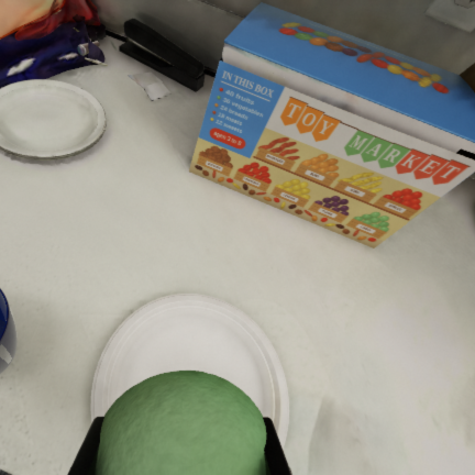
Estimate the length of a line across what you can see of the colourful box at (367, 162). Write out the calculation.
Physical size ≈ 23.5 cm
Edge pixels: (356, 241), (385, 48)
Apparent size = √((385 - 356)² + (241 - 48)²) = 195 px
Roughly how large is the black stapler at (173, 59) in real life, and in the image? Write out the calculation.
Physical size ≈ 15.8 cm
Edge pixels: (124, 33), (204, 76)
Apparent size = √((204 - 124)² + (76 - 33)²) = 91 px
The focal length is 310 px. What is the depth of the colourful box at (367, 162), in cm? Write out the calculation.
Depth = focal length × physical size / apparent size = 310 × 23.5 / 195 = 37.4 cm
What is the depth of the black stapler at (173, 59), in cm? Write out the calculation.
Depth = focal length × physical size / apparent size = 310 × 15.8 / 91 = 53.8 cm
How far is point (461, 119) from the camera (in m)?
0.308
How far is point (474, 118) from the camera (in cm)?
31.6
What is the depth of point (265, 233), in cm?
41.1
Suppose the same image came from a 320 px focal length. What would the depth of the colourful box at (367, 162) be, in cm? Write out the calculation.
Depth = focal length × physical size / apparent size = 320 × 23.5 / 195 = 38.6 cm
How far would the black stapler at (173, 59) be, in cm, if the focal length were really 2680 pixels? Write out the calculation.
Depth = focal length × physical size / apparent size = 2680 × 15.8 / 91 = 465.3 cm
